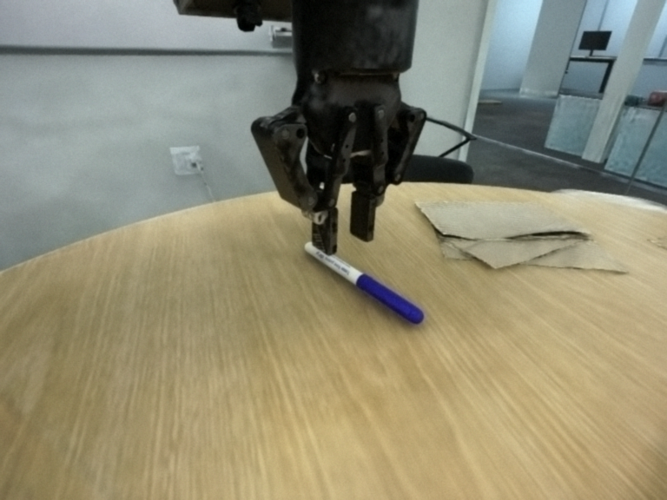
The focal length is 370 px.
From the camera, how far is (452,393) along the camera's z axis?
0.698ft

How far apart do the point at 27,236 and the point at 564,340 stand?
1768 millimetres

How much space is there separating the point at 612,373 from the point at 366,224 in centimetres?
18.7

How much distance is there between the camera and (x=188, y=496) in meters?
0.162

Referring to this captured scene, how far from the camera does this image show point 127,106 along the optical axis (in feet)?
4.410

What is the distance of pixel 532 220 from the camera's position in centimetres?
41.9

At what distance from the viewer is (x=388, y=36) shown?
197mm

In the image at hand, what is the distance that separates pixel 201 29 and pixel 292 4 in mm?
1362

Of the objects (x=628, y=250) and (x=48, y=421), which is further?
(x=628, y=250)

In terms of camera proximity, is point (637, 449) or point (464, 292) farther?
point (464, 292)

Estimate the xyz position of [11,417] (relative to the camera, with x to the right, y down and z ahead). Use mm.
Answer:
(-170, 89, 194)

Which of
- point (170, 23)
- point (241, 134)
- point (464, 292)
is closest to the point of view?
point (464, 292)

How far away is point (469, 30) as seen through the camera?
69.10 inches

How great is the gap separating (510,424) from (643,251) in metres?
0.290

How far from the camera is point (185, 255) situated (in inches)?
13.50

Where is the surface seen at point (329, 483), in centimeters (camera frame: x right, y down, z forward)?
(-0.2, 10.7, 16.8)

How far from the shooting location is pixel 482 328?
0.262m
